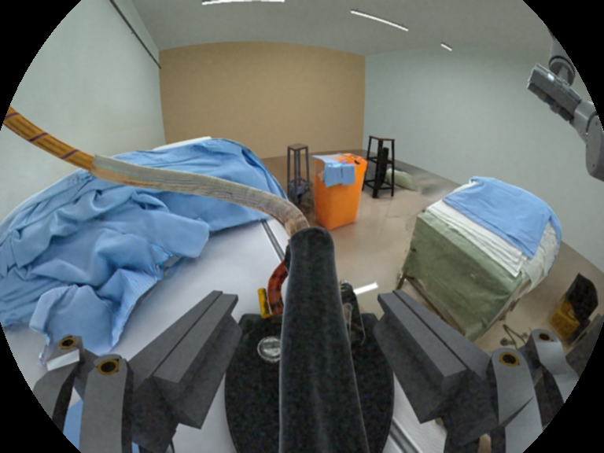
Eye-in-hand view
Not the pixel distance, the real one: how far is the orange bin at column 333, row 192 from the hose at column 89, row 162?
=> 1754mm
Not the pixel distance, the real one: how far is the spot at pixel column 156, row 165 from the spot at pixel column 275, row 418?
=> 395mm
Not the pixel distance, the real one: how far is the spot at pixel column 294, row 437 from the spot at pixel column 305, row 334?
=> 41mm
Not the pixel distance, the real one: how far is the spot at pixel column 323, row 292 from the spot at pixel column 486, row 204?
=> 1152mm
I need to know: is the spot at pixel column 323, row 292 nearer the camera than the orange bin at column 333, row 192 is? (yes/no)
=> Yes
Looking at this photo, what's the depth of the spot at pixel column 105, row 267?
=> 192mm
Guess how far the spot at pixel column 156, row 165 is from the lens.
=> 316mm
